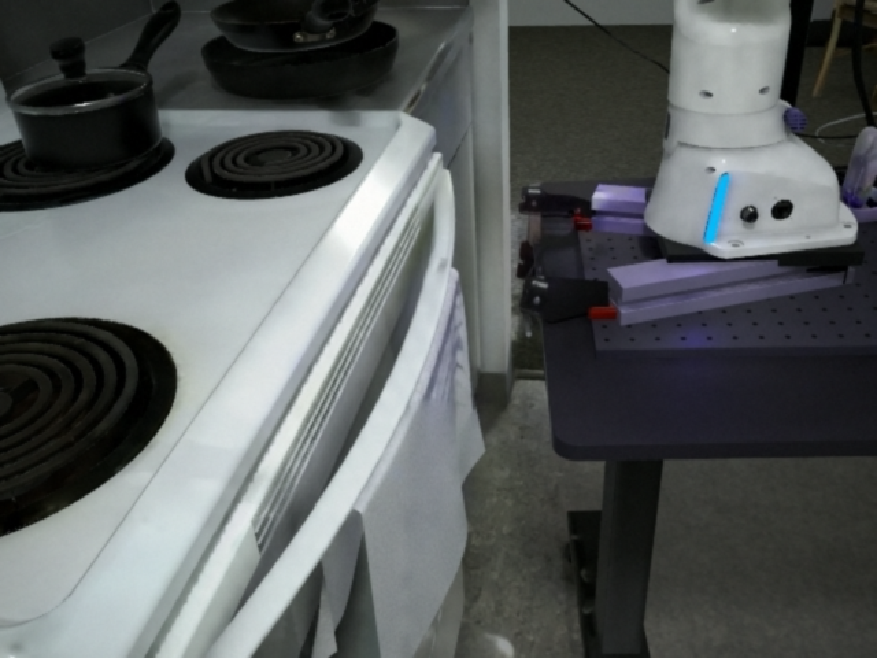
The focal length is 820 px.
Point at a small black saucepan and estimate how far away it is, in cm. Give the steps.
Pixel: (117, 132)
Opposite edges: (85, 111), (94, 168)
Size in the image = √((94 - 85)² + (168 - 111)²) = 58 px
Actual size ≈ 5.9 cm
Depth = focal length × actual size / size in the image = 820 × 5.9 / 58 = 83.4 cm
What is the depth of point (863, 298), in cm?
86.7
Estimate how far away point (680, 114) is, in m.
0.84
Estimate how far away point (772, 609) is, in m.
1.45
